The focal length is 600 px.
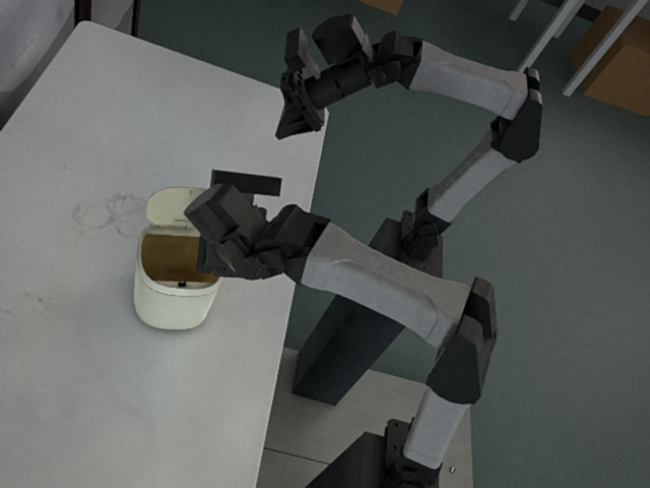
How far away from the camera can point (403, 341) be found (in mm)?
2061

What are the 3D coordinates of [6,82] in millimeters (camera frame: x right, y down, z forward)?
(-683, -345, 1295)

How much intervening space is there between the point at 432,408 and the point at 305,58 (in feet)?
1.842

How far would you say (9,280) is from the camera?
98.6 centimetres

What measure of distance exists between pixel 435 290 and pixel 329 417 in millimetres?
1205

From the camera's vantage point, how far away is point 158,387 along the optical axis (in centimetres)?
96.2

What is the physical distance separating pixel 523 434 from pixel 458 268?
25.62 inches

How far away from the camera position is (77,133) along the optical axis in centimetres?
120.6

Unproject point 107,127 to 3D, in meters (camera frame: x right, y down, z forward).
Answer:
(-0.447, -0.239, 1.240)

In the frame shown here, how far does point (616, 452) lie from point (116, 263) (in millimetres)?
1836

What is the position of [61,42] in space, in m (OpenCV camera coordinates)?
(-0.671, -0.513, 1.537)

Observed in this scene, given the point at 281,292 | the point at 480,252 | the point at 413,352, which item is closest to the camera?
the point at 281,292

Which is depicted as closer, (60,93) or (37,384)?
(37,384)

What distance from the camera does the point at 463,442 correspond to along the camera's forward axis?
6.146 feet

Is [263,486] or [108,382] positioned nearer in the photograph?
[108,382]

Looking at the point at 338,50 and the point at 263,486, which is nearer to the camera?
the point at 338,50

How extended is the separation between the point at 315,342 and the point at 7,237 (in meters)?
0.875

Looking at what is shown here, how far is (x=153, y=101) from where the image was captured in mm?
1327

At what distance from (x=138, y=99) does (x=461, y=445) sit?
136.6 centimetres

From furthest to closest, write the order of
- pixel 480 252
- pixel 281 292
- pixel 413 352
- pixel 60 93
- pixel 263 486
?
1. pixel 480 252
2. pixel 413 352
3. pixel 263 486
4. pixel 60 93
5. pixel 281 292

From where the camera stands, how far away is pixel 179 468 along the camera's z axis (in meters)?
0.902

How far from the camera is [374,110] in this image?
2757mm

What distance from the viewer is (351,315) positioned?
1.422 m
